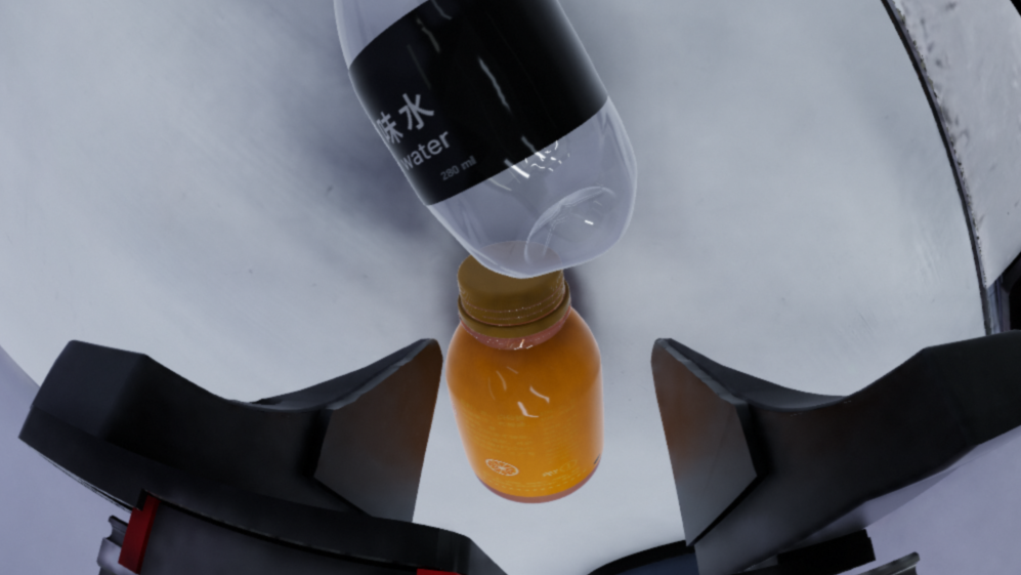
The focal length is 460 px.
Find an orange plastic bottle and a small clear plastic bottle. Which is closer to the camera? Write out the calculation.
Orange plastic bottle: at (502, 403), depth ≈ 15.2 cm
Small clear plastic bottle: at (439, 101), depth ≈ 9.6 cm
Comparison: 9.6 < 15.2
Closer to the camera: small clear plastic bottle
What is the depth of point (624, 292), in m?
0.205
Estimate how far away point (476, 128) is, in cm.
9.8
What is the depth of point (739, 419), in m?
0.075
